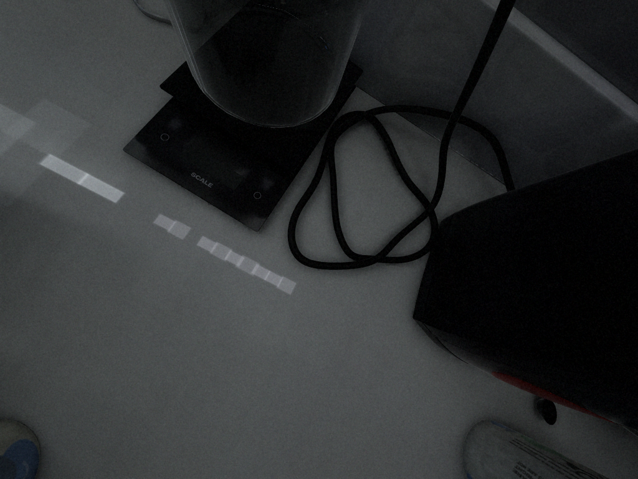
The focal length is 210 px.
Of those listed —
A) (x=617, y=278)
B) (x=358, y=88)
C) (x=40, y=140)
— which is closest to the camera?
(x=617, y=278)

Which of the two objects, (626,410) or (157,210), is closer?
(626,410)

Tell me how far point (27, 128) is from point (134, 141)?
0.077 m

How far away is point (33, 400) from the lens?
0.436 ft

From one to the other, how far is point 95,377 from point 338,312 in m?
0.178

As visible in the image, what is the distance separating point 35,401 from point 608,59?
0.456 metres

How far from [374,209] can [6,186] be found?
0.289 metres

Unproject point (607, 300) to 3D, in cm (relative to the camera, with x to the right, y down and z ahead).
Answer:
(12.6, 2.7, 9.1)

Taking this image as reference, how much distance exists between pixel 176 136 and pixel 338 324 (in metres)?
0.210

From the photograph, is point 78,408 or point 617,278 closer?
point 617,278

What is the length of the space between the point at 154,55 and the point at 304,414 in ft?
1.111

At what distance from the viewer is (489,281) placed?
14.2 cm

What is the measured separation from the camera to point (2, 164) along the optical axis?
0.494 ft

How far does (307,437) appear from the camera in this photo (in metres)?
0.163

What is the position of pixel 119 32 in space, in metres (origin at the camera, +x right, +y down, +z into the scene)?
(-0.179, -0.186, 0.186)

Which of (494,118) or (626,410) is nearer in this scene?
(626,410)

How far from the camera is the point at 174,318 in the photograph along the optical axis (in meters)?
0.157

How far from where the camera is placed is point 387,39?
0.185 m

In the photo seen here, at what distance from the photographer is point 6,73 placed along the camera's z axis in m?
0.161

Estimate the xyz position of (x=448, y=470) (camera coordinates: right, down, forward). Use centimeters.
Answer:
(11.4, 20.3, 18.2)

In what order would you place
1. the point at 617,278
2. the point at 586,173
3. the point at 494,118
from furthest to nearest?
the point at 494,118, the point at 586,173, the point at 617,278

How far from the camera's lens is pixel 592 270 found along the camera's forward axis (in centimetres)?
9.9

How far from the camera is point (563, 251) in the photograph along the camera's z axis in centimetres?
11.2
